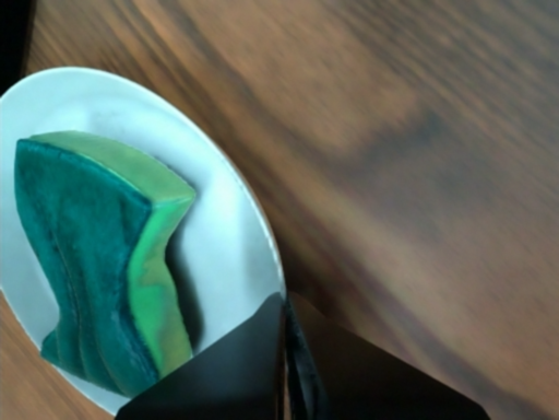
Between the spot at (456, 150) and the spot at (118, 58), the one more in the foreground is the spot at (456, 150).
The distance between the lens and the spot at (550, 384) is 10.3 centimetres.
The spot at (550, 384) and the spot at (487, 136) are 9.7 centimetres apart.
